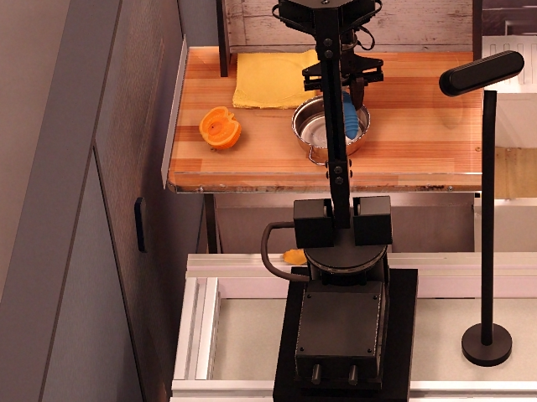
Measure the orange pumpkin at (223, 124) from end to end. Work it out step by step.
Real size ≈ 4.9 cm
Edges: (206, 142), (234, 114)
Apparent size = √((234 − 206)² + (142 − 114)²) = 40 px
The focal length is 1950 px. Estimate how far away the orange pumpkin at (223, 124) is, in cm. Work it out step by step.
Depth = focal length × real size ÷ apparent size = 1950 × 4.9 ÷ 40 = 238.9 cm
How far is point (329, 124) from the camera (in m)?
2.103
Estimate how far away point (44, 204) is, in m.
2.124
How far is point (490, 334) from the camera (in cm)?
226.2
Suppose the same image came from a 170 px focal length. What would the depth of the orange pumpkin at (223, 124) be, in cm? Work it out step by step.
Depth = focal length × real size ÷ apparent size = 170 × 4.9 ÷ 40 = 20.8 cm
